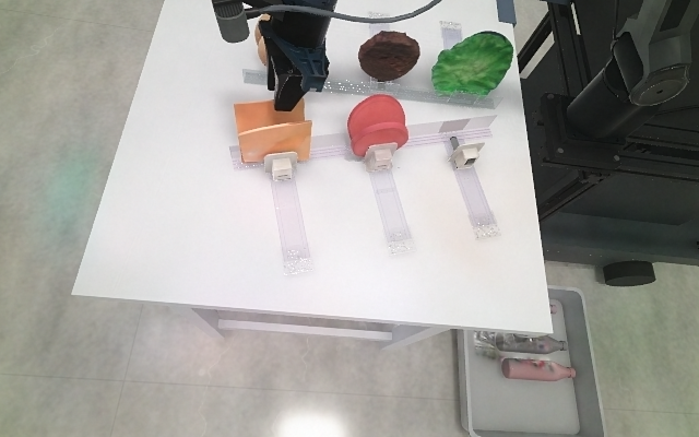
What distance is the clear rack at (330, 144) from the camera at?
That's 59.2 centimetres.
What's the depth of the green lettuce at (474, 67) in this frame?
63.0 centimetres, roughly.
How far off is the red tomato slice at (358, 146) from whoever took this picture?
Roughly 55.0 centimetres from the viewpoint.
